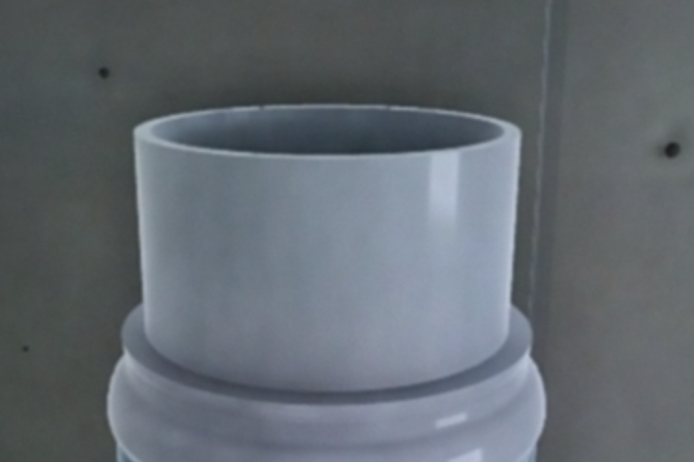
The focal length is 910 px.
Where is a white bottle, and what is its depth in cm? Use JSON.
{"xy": [260, 364], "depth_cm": 6.5}
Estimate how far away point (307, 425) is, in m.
0.063
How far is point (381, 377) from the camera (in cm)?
6.4
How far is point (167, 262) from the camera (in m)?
0.067
